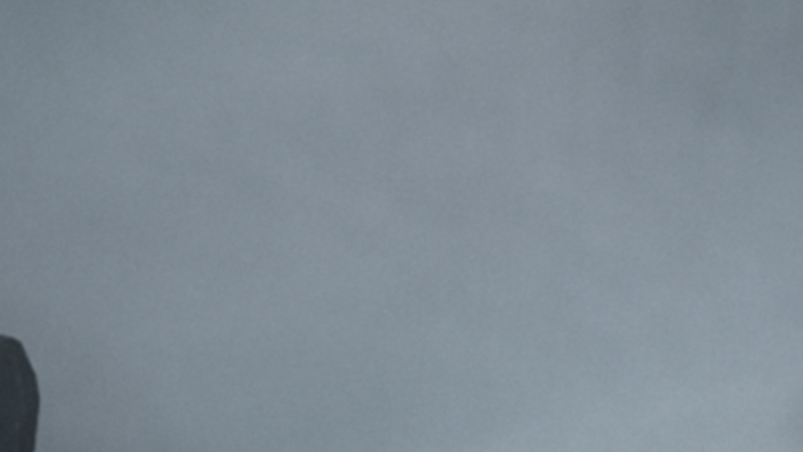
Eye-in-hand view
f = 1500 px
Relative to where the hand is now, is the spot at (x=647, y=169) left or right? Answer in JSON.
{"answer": "right"}

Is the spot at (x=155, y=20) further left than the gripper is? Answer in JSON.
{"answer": true}

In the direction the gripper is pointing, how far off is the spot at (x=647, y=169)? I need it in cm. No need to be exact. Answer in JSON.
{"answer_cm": 10}

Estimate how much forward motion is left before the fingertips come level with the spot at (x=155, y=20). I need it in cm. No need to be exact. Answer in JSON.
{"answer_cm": 10}

